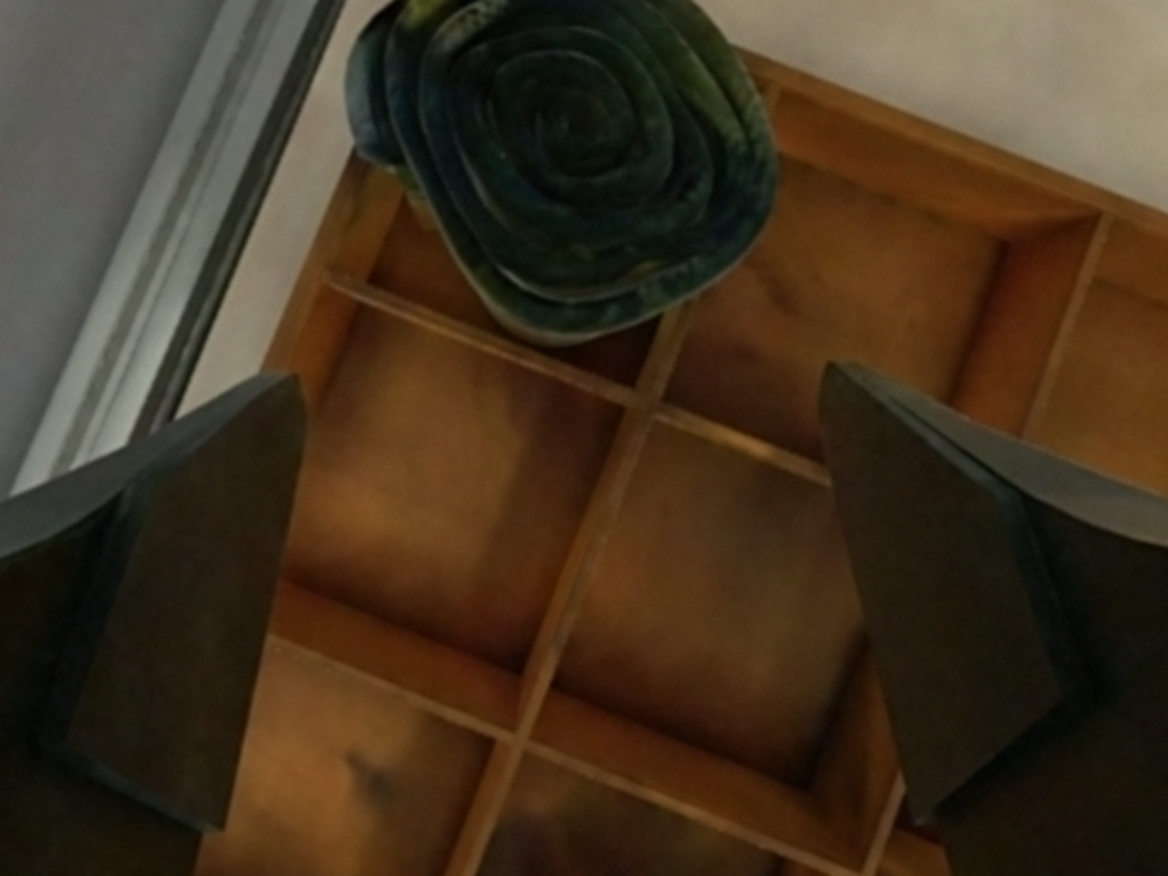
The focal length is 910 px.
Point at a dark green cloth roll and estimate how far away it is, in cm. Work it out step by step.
Pixel: (551, 148)
Edge pixels: (443, 233), (706, 13)
Size in the image = √((706 - 443)² + (233 - 13)²) = 343 px
True size ≈ 7.3 cm
Distance = focal length × true size / size in the image = 910 × 7.3 / 343 = 19.4 cm
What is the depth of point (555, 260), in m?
0.191
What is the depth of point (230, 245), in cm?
32.3
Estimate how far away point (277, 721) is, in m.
0.251
